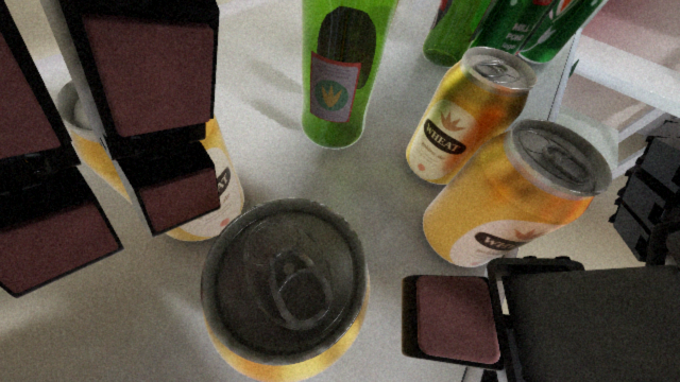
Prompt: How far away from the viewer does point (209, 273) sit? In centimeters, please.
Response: Approximately 8.1 centimeters.

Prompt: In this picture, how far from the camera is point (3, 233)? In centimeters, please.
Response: Approximately 6.0 centimeters.

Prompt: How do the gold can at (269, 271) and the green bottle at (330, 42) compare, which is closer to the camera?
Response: The gold can.

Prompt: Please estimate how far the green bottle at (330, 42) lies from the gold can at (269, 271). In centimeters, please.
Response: Approximately 16.0 centimeters.

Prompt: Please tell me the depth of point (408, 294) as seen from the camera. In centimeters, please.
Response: Approximately 8.3 centimeters.

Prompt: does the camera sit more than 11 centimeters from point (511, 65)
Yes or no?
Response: Yes.

